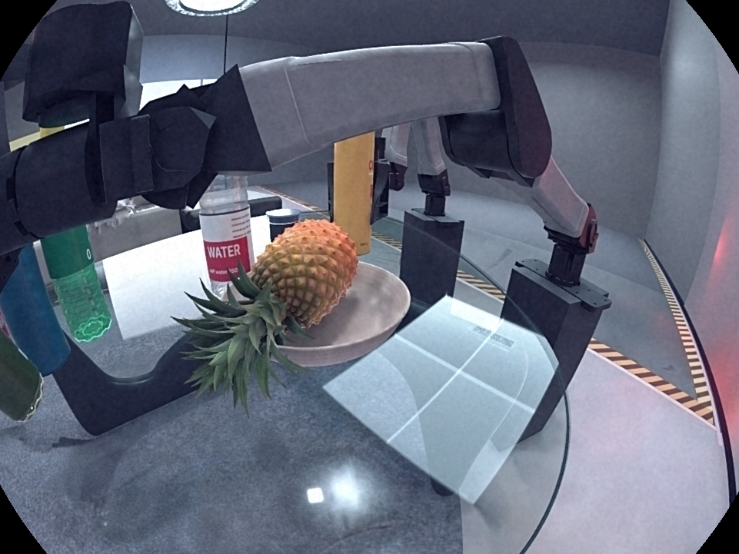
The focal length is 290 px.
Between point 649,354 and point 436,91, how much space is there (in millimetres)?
1327

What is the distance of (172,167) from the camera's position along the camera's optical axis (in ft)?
0.320

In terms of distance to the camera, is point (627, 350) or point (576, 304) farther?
point (627, 350)

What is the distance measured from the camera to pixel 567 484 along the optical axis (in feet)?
1.327

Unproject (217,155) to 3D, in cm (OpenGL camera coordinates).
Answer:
(-6.8, 5.5, -11.1)

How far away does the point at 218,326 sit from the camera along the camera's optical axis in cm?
18.1

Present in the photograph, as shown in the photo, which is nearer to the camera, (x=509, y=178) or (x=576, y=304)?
(x=509, y=178)

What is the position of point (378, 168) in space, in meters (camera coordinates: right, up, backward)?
(0.016, 0.195, -0.500)

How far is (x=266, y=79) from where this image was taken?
107 millimetres

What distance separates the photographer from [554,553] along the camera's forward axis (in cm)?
27.2

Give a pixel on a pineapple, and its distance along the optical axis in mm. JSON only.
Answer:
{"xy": [315, 260], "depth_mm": 240}

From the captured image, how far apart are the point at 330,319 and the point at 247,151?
0.690 feet

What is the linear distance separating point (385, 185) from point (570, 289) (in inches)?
14.82

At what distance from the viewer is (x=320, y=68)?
123 millimetres

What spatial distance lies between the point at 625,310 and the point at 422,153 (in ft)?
4.447

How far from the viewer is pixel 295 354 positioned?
0.204 metres

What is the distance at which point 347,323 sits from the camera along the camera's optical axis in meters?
0.294

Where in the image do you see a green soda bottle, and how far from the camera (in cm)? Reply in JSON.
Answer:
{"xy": [84, 310], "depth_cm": 20.8}

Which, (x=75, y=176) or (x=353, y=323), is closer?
(x=75, y=176)
